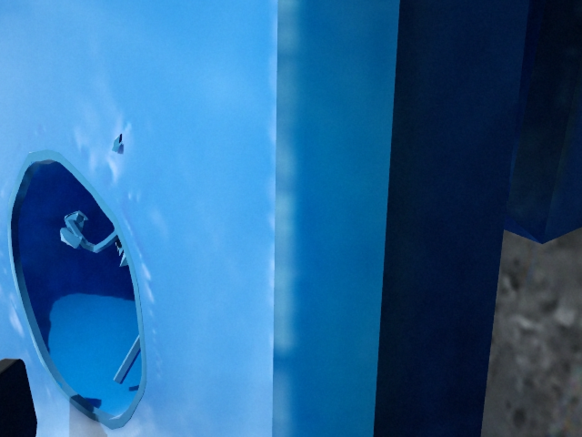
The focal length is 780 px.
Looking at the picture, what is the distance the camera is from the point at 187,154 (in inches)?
3.38

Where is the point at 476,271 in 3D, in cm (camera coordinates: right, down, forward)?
(2.2, 0.6, 9.1)

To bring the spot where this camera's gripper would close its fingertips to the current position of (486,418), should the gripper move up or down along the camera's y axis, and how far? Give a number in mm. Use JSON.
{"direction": "down", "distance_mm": 66}

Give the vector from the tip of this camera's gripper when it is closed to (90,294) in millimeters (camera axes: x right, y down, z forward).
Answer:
(-41, -14, 21)

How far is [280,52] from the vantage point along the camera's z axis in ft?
0.236

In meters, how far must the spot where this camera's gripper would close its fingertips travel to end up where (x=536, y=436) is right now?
0.260

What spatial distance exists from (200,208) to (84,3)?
0.031 metres

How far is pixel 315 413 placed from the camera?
84 millimetres

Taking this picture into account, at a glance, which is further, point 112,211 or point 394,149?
point 112,211

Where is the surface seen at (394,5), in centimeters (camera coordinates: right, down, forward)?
(0.9, -1.9, 7.0)

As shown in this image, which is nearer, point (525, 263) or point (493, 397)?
point (525, 263)

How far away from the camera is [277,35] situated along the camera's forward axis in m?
0.071

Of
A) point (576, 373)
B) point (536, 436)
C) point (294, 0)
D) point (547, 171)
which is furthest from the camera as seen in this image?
point (536, 436)

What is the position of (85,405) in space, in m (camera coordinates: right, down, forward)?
(-0.031, 0.028, 0.120)

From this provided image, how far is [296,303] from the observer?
0.262 feet

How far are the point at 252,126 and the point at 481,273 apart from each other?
34 mm

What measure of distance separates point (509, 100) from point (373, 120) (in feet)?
0.071

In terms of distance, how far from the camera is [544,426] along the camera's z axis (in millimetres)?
341

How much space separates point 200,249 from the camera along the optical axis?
0.288ft

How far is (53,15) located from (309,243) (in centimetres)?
4.9

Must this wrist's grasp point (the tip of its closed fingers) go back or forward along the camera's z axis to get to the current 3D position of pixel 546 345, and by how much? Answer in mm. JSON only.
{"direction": "forward", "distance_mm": 215}

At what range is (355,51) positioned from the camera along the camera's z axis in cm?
7.2

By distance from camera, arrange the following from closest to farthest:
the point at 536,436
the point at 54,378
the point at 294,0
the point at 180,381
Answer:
the point at 294,0 < the point at 180,381 < the point at 54,378 < the point at 536,436

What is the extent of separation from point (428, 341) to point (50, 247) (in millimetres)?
73

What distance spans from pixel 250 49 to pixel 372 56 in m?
0.012

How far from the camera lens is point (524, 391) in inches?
13.59

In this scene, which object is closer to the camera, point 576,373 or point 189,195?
point 189,195
